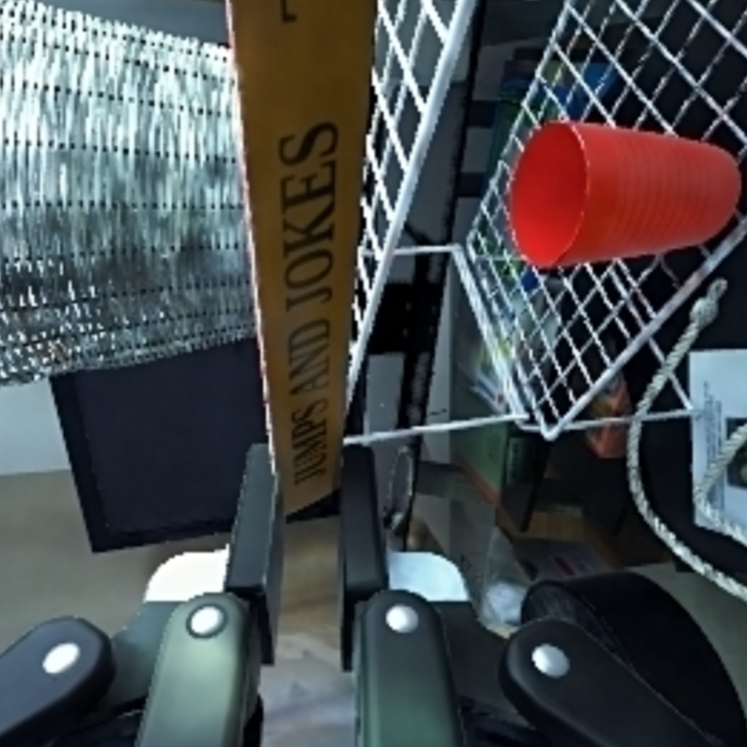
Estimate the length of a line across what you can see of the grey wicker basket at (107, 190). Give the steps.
Physical size ≈ 23.2 cm
Edges: (19, 3), (55, 374)
Size in pixels = √((55 − 19)² + (374 − 3)²) = 373 px
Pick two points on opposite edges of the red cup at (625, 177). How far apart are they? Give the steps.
Physical size ≈ 6.4 cm
Edges: (625, 129), (625, 256)
Size in pixels = 256 − 129 = 127 px
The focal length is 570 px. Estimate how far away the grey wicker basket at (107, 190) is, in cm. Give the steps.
Depth = focal length × physical size / size in pixels = 570 × 23.2 / 373 = 35.5 cm
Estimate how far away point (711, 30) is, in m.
0.536
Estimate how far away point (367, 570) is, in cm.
8.9
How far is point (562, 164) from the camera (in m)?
0.339
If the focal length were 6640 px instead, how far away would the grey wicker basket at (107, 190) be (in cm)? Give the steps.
Depth = focal length × physical size / size in pixels = 6640 × 23.2 / 373 = 413.0 cm
